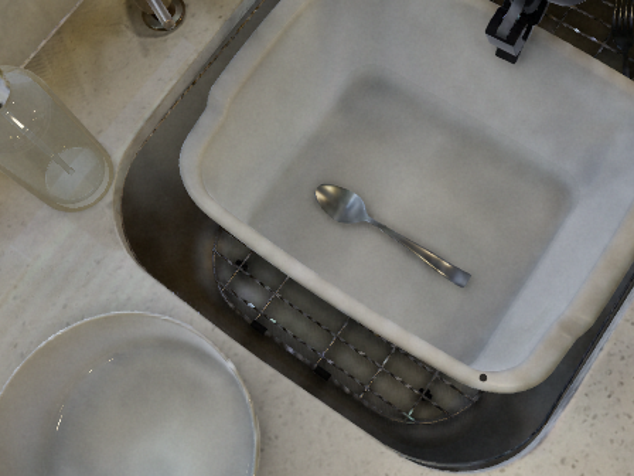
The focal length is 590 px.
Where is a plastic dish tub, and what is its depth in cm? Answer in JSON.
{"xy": [338, 139], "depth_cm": 67.8}
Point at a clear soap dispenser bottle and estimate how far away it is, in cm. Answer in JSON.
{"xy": [44, 156], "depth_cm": 39.5}
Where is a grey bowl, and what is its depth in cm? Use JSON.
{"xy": [171, 455], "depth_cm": 42.8}
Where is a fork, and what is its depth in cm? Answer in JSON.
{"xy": [626, 34], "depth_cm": 72.8}
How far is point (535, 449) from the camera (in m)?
0.421
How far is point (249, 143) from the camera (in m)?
0.594
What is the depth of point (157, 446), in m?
0.430
